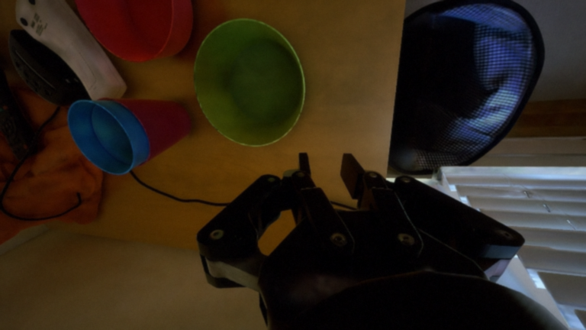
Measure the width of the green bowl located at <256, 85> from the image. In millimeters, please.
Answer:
120
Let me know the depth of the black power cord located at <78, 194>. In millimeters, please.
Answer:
355
